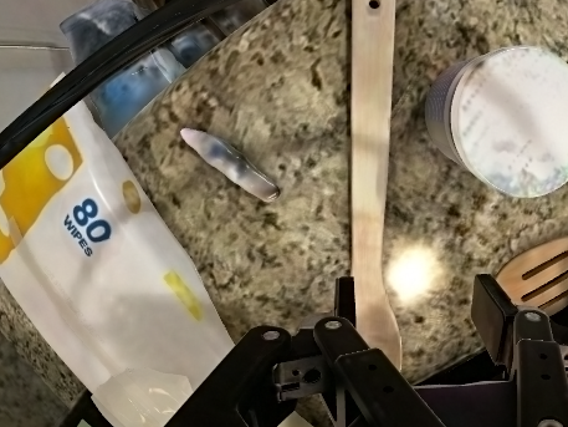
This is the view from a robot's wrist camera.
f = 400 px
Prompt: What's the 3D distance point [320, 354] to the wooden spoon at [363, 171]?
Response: 14.0 cm

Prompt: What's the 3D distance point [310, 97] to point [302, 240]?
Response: 9.0 cm

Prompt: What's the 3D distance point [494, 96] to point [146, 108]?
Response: 21.0 cm

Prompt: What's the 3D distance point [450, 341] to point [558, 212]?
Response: 12.3 cm

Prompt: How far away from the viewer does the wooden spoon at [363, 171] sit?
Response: 23.1 cm

